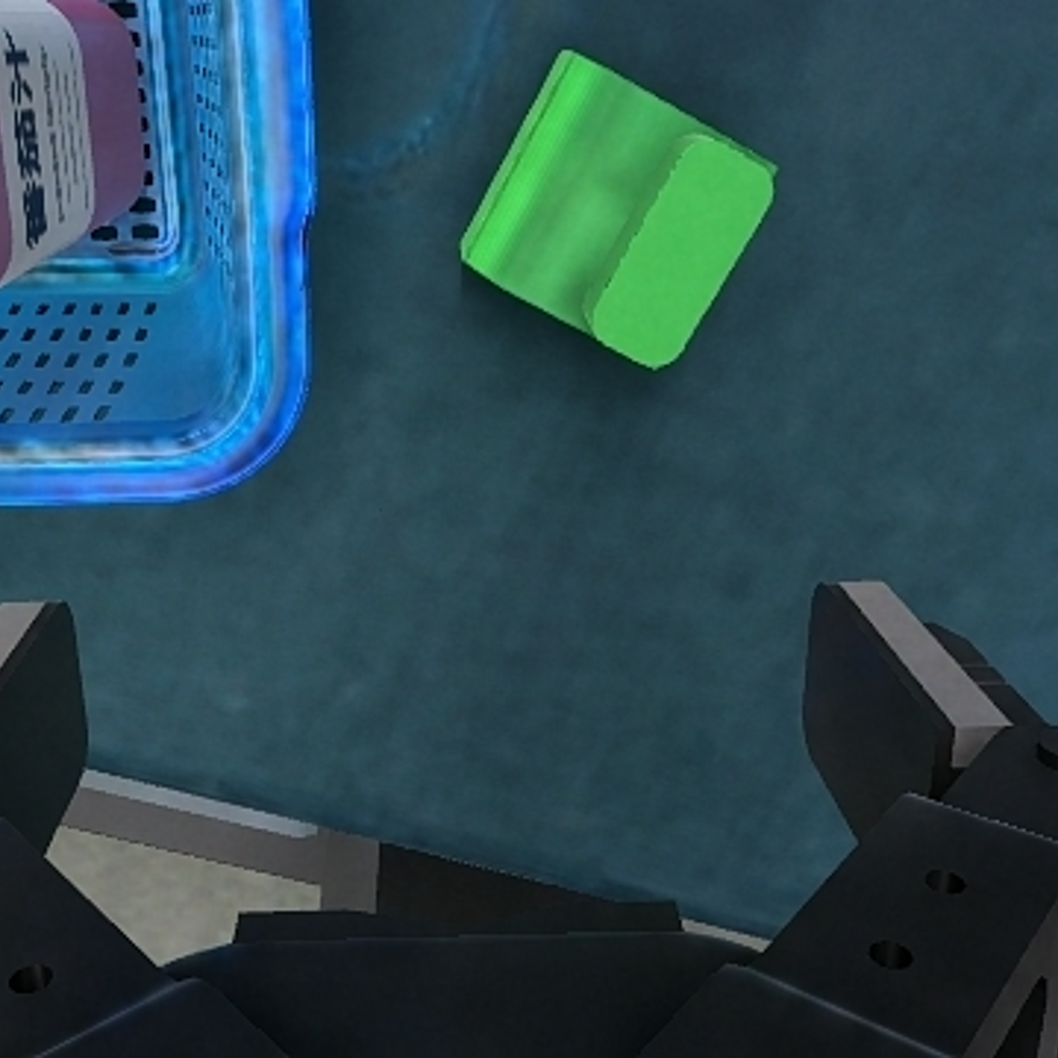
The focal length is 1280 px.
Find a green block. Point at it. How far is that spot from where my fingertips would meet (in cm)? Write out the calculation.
Where the fingertips would meet: at (444, 645), depth ≈ 15.6 cm
Green block: at (656, 221), depth ≈ 32.5 cm
Forward = object depth - fingertip depth = 32.5 - 15.6 = 16.9 cm
Right of the fingertips ≈ 5.4 cm
Down from the fingertips ≈ -9.2 cm
Total distance = √(forward² + right² + down²) = √(16.9² + 5.4² + (-9.2)²) = 20.0 cm
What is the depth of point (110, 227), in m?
0.38
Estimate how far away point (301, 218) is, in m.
0.28
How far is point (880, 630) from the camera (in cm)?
13.1
